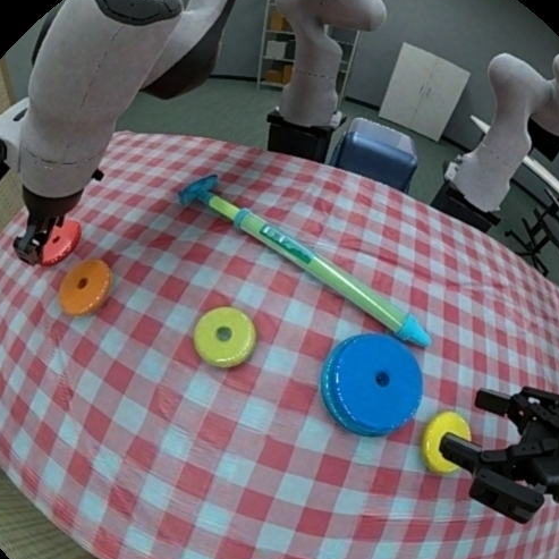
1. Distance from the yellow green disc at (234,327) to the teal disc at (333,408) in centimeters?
Approximately 13.2 cm
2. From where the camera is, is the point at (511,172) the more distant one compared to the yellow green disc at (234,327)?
Yes
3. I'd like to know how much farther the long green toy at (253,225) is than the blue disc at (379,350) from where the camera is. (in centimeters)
Approximately 8.9 cm
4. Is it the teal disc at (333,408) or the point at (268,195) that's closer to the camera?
The teal disc at (333,408)
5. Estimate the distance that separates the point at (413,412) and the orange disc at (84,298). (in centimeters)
Approximately 40.4 cm
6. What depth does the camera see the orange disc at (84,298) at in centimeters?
Approximately 26.7 cm
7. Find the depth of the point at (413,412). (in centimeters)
Approximately 21.8 cm
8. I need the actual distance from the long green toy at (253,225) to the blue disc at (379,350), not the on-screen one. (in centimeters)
Approximately 22.2 cm
